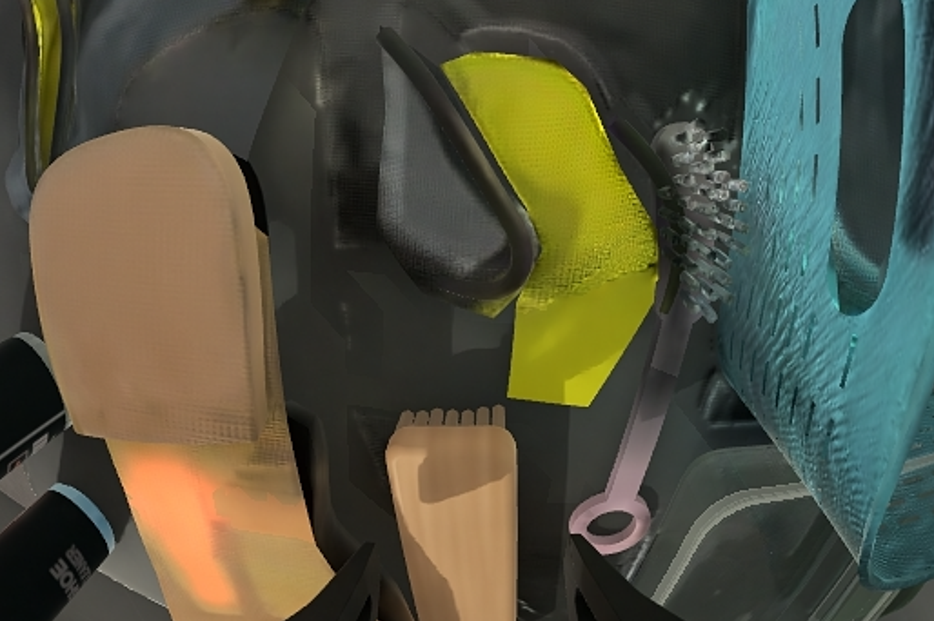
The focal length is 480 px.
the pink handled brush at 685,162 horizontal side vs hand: right
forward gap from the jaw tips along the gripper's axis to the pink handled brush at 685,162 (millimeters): 23
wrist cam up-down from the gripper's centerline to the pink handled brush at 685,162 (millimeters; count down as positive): -101
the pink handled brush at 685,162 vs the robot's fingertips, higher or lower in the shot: higher
